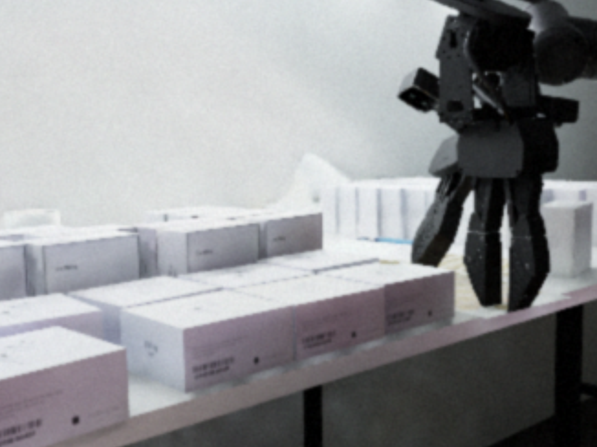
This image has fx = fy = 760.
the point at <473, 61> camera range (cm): 66.1
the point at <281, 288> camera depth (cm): 66.2
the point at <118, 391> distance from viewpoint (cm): 47.7
